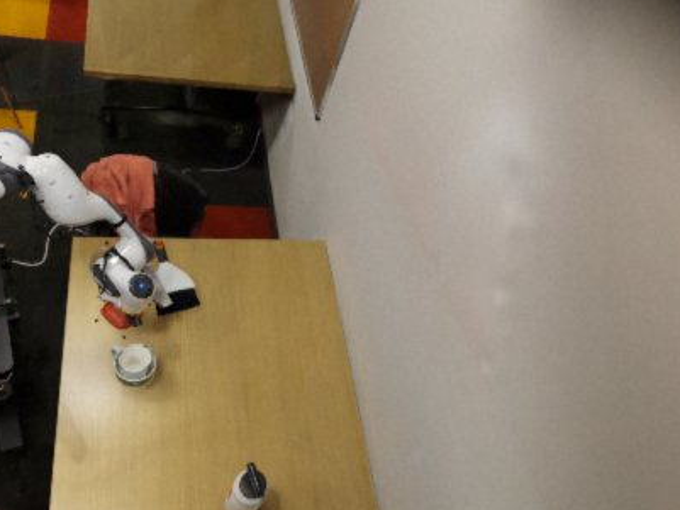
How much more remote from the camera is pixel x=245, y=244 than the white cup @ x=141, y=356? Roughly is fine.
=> Approx. 0.4 meters
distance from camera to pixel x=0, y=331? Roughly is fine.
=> Approx. 1.7 meters
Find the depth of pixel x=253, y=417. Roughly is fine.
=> Approx. 1.8 meters
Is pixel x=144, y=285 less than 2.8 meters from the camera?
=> Yes
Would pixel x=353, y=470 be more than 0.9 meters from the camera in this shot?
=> Yes
